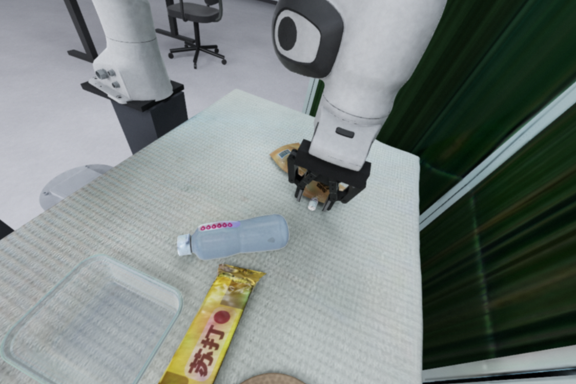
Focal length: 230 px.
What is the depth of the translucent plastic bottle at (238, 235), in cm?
35.2
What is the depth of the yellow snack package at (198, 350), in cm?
25.0
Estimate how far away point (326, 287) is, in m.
0.35
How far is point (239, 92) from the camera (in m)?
0.75
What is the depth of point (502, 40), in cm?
62.3
